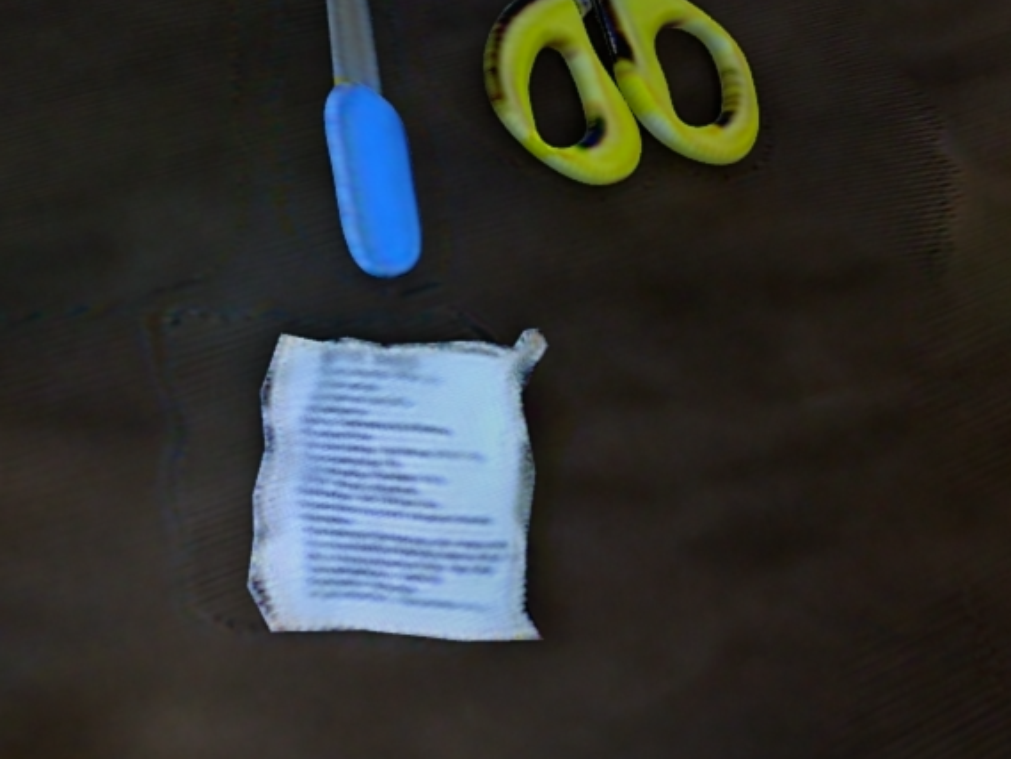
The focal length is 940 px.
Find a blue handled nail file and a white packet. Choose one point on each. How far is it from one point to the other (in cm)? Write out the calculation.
Blue handled nail file: at (388, 221), depth ≈ 16.4 cm
White packet: at (363, 436), depth ≈ 14.6 cm
Difference in the image plane ≈ 3.6 cm
Depth difference = 16.4 - 14.6 = 1.8 cm
Distance = √(difference in the image plane² + depth difference²) = √(3.6² + 1.8²) = 4.0 cm
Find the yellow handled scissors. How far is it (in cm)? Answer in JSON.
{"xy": [510, 48], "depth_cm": 17.9}
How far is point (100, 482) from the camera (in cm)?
14.4
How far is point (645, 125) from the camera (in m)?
0.181
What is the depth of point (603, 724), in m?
0.141
